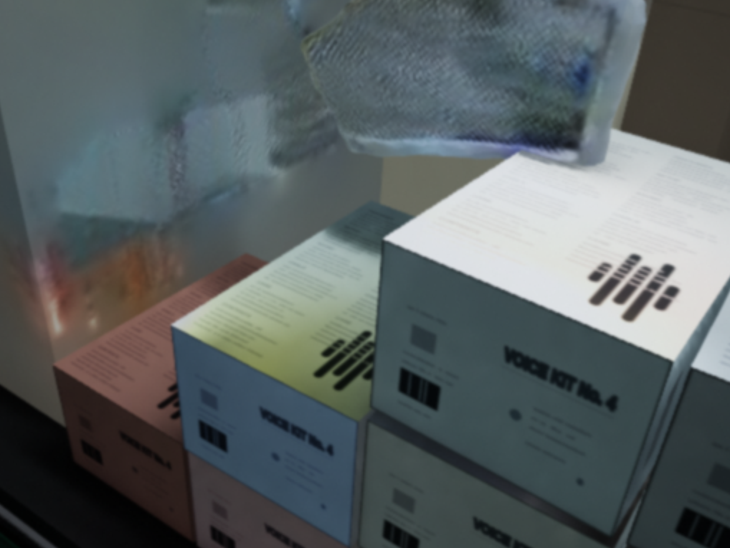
Say the depth of the point at (396,373).

16.0 in

What's the z-distance of the point at (545,241) from the camera?

15.0 in

Quick one: depth of the point at (631,433)?

13.0 in

Estimate depth: the point at (191,416).

20.7 in

Tell which is farther away: the point at (707,182) or the point at (567,345).

The point at (707,182)

Camera distance of the point at (646,481)?

15.7 in

Give an estimate of the distance between the point at (707,182) and the point at (191,416).

14.2 in

